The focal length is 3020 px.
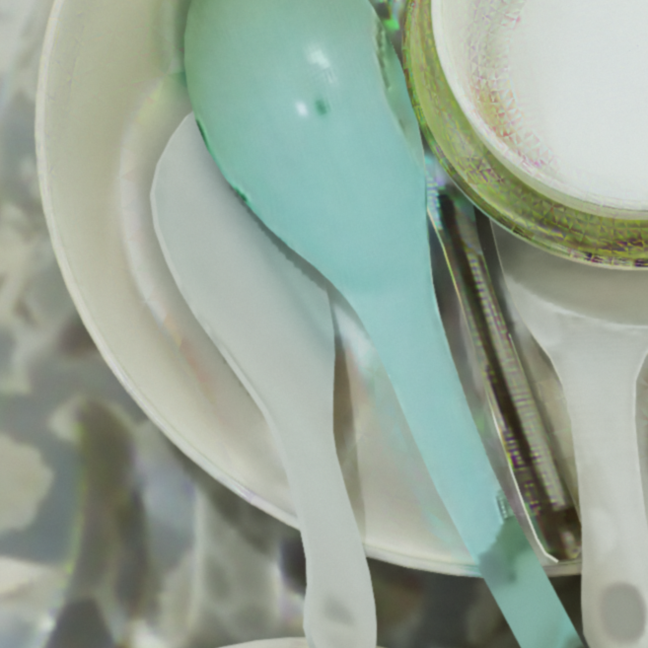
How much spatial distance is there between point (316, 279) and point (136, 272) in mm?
50

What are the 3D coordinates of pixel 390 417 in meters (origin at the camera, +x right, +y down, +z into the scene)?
(0.017, 0.024, 0.777)

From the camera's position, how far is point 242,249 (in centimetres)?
77.7

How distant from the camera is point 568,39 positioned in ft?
2.48

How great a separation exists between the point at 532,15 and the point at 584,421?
10.6 centimetres

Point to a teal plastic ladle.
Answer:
(309, 41)

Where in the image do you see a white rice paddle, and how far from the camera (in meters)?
(260, 301), 0.768 meters

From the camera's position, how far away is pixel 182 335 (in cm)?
76.3

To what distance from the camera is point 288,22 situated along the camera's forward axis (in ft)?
2.57

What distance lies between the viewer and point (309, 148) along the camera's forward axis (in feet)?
2.56

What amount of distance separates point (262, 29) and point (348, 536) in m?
0.15

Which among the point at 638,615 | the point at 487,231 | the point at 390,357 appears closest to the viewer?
the point at 638,615

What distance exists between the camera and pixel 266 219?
2.511 ft

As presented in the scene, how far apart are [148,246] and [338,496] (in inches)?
3.85

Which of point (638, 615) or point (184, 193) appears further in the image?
point (184, 193)

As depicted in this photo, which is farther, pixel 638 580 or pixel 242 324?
pixel 242 324

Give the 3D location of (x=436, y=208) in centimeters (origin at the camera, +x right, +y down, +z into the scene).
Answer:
(2.9, -2.9, 77.0)

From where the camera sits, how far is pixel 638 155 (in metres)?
0.75

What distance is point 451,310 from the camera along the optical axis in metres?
0.79
